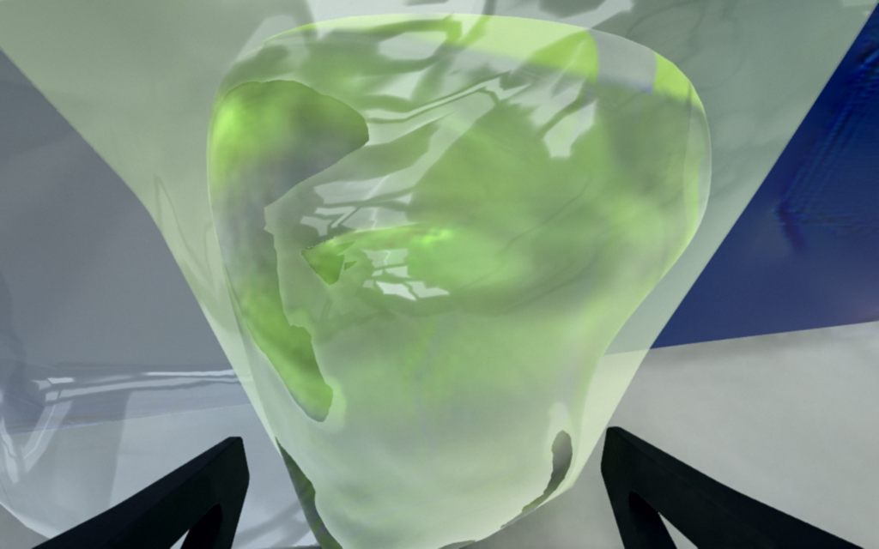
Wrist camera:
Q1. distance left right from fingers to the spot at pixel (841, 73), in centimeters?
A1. 11 cm to the right

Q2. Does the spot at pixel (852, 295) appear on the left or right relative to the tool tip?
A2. right

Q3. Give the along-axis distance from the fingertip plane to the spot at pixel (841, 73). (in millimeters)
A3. 37 mm

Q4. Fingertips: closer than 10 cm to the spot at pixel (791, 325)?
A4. no

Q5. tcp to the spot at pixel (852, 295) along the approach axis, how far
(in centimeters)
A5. 7 cm

